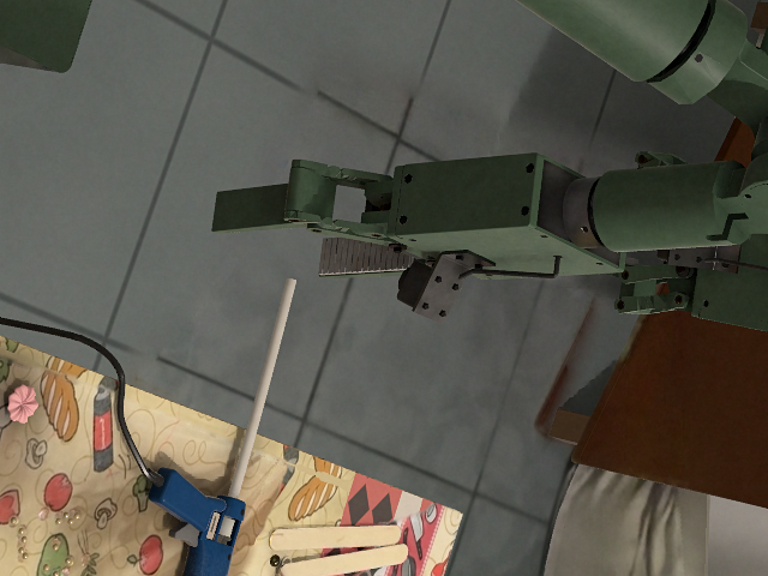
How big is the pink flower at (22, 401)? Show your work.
True size ~ 2.3 cm
Edges: (10, 419), (33, 387)
Size in pixels = sqrt((33 - 10)**2 + (419 - 387)**2) = 39 px
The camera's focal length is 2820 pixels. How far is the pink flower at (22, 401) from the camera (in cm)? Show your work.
Depth = focal length * true size / size in pixels = 2820 * 2.3 / 39 = 166.3 cm
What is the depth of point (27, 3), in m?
2.302
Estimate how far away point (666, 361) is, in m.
2.959
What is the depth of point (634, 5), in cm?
135.3
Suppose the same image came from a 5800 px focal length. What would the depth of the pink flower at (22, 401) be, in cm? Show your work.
Depth = focal length * true size / size in pixels = 5800 * 2.3 / 39 = 342.1 cm
